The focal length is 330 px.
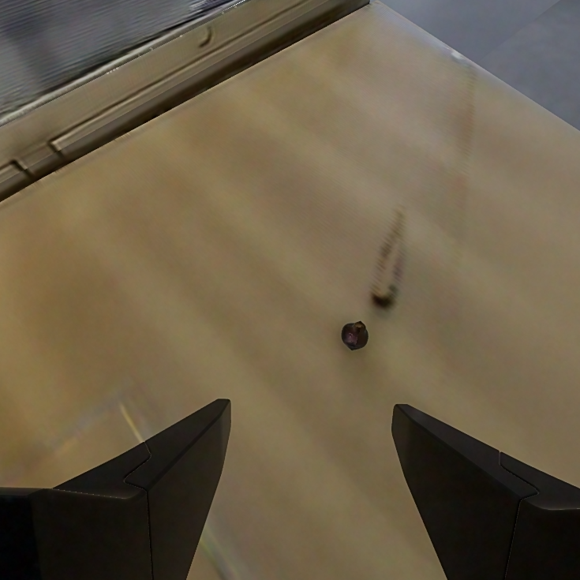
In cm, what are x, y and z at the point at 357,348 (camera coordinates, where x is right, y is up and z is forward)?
(4.8, -4.2, 23.4)

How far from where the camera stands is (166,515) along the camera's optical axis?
0.198ft

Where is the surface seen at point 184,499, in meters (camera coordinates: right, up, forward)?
(-0.022, -0.044, 0.067)

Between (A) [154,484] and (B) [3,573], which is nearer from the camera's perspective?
(B) [3,573]

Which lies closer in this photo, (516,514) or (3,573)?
(3,573)

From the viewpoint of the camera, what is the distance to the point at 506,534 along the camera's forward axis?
0.183ft

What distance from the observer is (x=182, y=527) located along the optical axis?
0.221 ft

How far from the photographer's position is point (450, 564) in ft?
0.23

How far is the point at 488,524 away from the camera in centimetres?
6.0

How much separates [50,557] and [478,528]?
70mm

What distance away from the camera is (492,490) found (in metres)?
0.06

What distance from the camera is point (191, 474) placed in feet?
0.23

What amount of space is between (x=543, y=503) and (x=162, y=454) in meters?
0.07

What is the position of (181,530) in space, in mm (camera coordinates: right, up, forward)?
(-22, -50, 67)

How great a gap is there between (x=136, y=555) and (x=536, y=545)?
0.06 metres

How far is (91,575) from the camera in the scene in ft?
0.13

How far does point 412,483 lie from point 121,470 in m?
0.07

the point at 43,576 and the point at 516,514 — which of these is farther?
the point at 516,514

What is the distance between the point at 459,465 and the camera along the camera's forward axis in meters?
0.07
